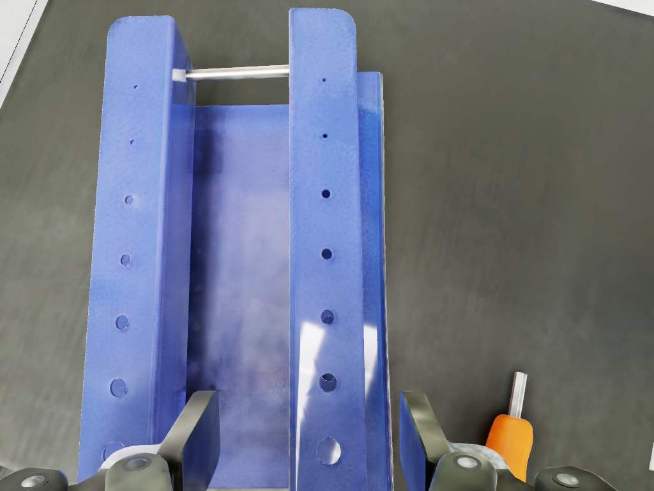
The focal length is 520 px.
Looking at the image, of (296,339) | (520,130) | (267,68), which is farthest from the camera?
(520,130)

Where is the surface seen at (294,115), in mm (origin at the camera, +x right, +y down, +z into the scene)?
(-12, -47, 187)

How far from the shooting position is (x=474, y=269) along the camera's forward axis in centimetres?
25.9

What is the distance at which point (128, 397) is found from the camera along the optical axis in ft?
0.567

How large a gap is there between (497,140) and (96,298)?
205 millimetres

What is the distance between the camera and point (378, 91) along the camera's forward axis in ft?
0.783

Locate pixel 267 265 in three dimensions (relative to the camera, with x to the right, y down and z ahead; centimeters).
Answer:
(-3.0, 1.0, 26.0)

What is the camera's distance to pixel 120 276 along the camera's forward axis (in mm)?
179

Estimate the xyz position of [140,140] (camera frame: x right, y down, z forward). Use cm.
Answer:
(-6.7, -3.8, 18.8)

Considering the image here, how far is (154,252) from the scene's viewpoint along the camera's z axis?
180mm

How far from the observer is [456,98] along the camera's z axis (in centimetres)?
27.5

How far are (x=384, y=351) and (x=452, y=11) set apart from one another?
18.9cm

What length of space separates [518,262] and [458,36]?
125 millimetres

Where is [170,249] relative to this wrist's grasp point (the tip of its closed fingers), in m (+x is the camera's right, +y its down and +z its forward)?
(-0.053, -0.050, 0.034)

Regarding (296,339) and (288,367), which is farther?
(288,367)

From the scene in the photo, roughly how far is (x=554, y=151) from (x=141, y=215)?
0.673 ft

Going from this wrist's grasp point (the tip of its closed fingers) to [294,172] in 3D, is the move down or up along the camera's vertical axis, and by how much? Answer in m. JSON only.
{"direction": "up", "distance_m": 0.078}

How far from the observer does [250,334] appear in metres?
0.254

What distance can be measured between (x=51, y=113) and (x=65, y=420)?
0.521ft

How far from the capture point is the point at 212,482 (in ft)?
0.795

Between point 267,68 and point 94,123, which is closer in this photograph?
point 267,68

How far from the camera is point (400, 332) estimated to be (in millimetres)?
255

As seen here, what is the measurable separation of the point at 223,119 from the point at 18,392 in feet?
0.554

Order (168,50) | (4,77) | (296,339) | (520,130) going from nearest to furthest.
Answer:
1. (296,339)
2. (168,50)
3. (520,130)
4. (4,77)

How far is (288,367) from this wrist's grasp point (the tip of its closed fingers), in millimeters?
95

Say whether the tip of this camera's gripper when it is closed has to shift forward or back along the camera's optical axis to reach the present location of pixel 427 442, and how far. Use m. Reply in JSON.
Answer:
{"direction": "back", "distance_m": 0.036}

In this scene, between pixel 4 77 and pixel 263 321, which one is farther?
pixel 4 77
